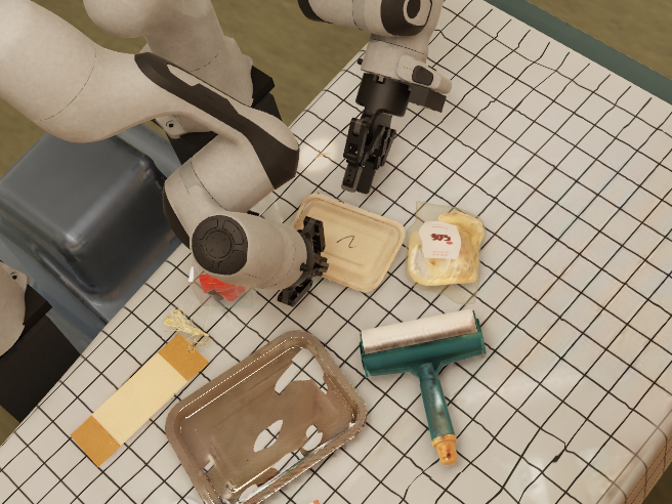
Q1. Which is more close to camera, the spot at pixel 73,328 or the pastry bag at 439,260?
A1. The pastry bag at 439,260.

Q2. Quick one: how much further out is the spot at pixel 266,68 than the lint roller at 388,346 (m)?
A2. 1.26 meters.

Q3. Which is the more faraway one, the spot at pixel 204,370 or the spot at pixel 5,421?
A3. The spot at pixel 5,421.

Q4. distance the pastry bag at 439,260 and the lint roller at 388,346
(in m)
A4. 0.15 meters.

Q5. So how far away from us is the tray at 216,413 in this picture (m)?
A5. 1.63 meters.

